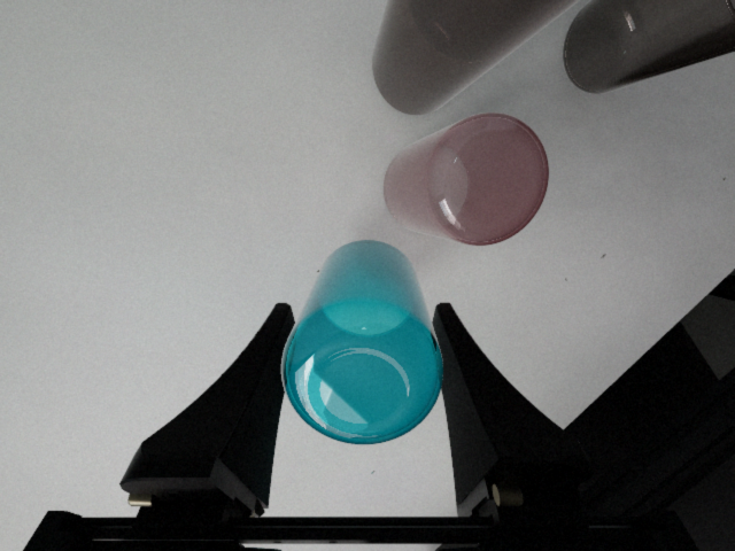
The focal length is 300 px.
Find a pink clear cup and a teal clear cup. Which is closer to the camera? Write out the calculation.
Pink clear cup: pixel (458, 200), depth: about 13.7 cm
Teal clear cup: pixel (370, 348), depth: about 10.1 cm
Comparison: 10.1 < 13.7
Closer to the camera: teal clear cup
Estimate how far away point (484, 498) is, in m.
0.083
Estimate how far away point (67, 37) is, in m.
0.185
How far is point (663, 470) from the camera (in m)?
0.311
